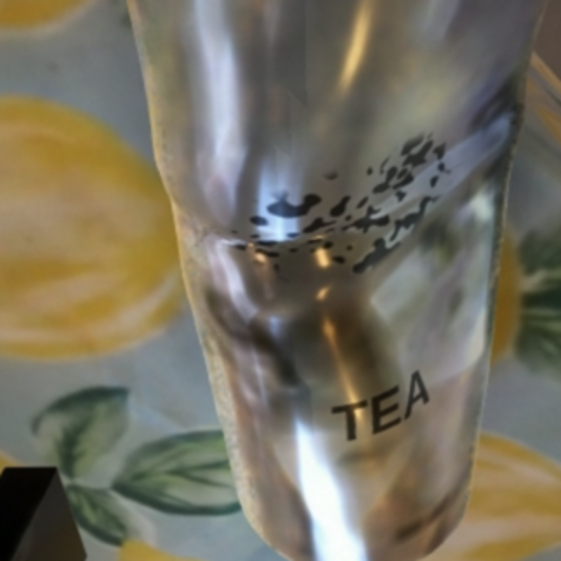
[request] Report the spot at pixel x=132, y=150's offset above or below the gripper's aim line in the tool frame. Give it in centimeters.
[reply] Up by 2.8 cm.
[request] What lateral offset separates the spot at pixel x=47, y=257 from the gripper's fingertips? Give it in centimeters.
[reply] Left by 6.9 cm.
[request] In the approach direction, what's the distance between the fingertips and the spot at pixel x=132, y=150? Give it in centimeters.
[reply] Approx. 5.6 cm.
